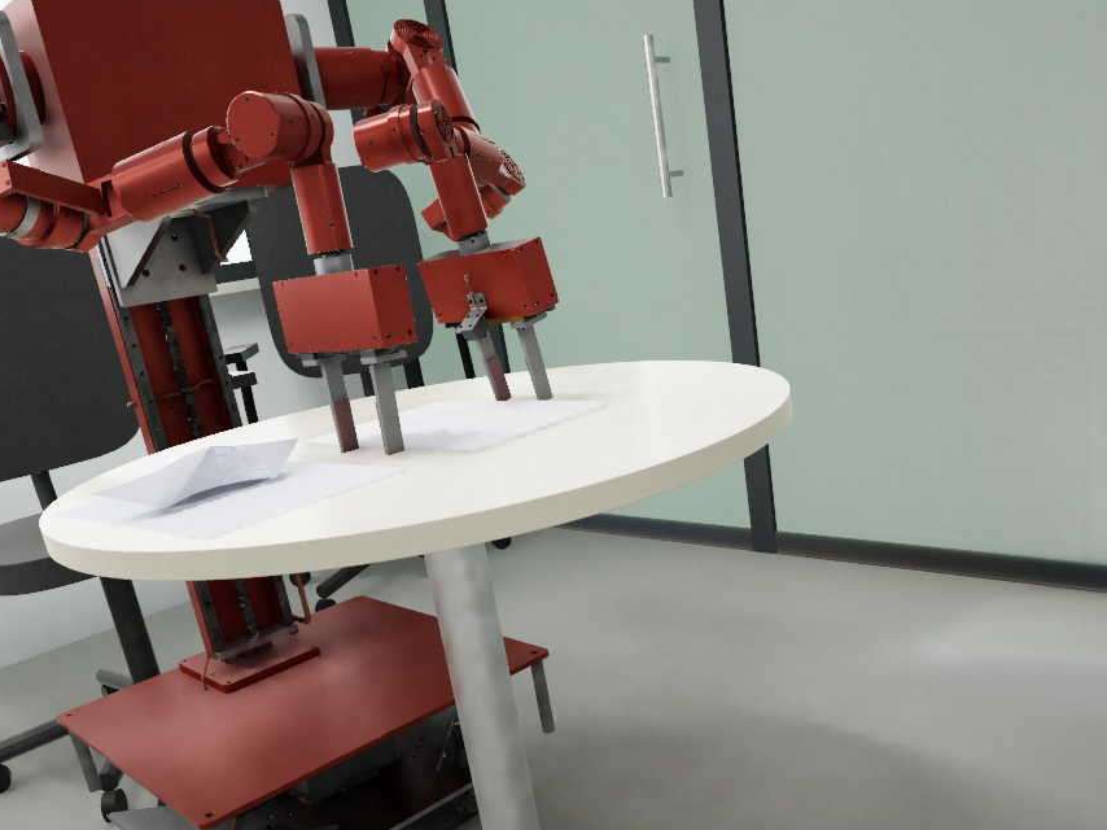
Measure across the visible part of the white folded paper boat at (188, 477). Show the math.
Physical size ≈ 17.4 cm
Edges: (116, 499), (294, 447)
Size in pixels = √((294 - 116)² + (499 - 447)²) = 185 px
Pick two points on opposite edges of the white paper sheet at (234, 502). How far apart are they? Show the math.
Physical size ≈ 25.1 cm
Edges: (121, 525), (403, 468)
Size in pixels = √((403 - 121)² + (525 - 468)²) = 288 px
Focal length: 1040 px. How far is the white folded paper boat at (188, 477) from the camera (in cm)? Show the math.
Distance = focal length × physical size / size in pixels = 1040 × 17.4 / 185 = 97.8 cm
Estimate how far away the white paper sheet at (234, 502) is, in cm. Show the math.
Distance = focal length × physical size / size in pixels = 1040 × 25.1 / 288 = 90.6 cm
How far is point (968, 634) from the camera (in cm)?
205.0
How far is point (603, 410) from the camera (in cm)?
110.9
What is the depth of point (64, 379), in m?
2.129
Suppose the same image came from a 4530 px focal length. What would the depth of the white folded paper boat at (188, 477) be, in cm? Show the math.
Distance = focal length × physical size / size in pixels = 4530 × 17.4 / 185 = 426.1 cm
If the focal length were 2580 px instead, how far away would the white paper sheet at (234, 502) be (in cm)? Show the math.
Distance = focal length × physical size / size in pixels = 2580 × 25.1 / 288 = 224.9 cm
